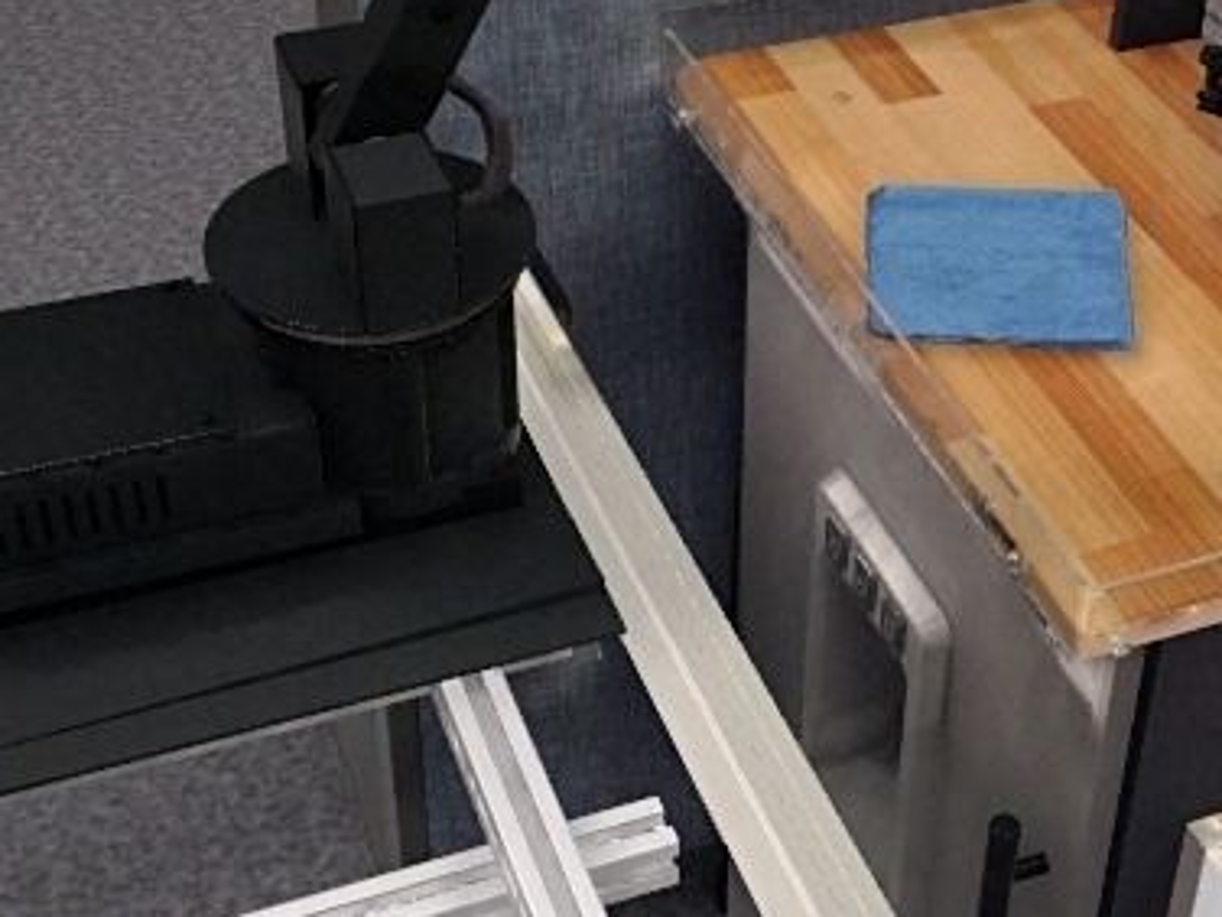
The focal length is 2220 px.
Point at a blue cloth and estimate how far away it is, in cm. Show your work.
Position in the image: (1012, 287)
Edges: (868, 262), (1127, 270)
Span in pixels = √((1127 - 868)² + (270 - 262)²) = 259 px
True span ≈ 10.4 cm
Distance from the camera = focal length × true span / span in pixels = 2220 × 10.4 / 259 = 89.1 cm
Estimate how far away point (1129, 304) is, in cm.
86.9
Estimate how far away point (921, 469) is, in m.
0.884
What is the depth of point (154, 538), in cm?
70.0
